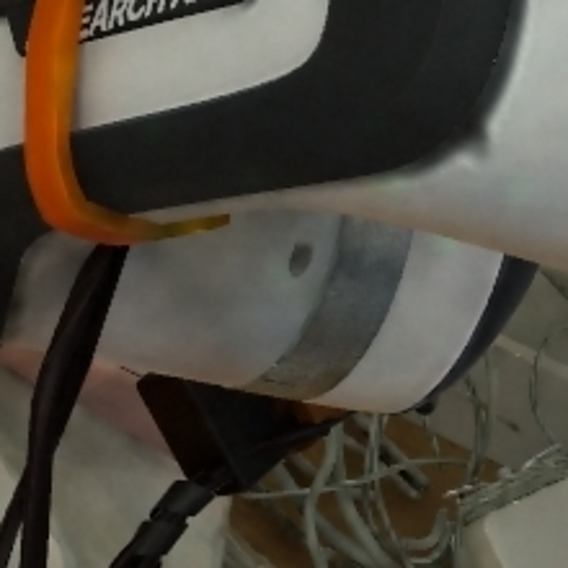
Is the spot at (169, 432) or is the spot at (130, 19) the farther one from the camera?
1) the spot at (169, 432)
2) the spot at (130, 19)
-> 1
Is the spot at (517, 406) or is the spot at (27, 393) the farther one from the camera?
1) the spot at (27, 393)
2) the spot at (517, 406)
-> 2
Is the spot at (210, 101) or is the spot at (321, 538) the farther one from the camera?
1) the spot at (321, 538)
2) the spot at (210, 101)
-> 1
